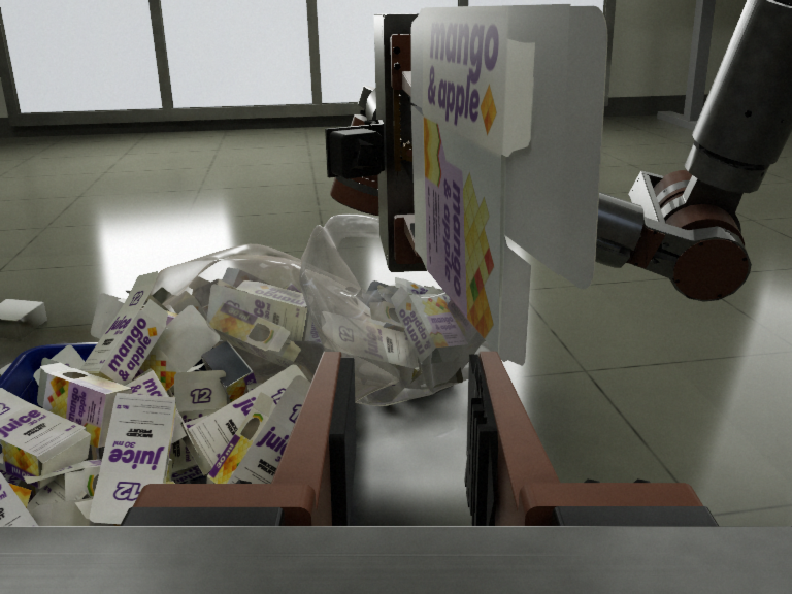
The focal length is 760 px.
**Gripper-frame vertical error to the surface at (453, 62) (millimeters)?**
up: 71 millimeters

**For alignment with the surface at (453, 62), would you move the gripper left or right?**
right

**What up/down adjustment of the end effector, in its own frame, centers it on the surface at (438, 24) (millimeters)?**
up: 82 millimeters

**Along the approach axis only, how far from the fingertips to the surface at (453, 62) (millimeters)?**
112 millimeters

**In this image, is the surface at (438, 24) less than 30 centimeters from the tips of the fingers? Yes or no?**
yes

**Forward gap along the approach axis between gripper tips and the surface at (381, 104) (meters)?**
0.300 meters

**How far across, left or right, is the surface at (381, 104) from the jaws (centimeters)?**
left: 1.2 centimeters

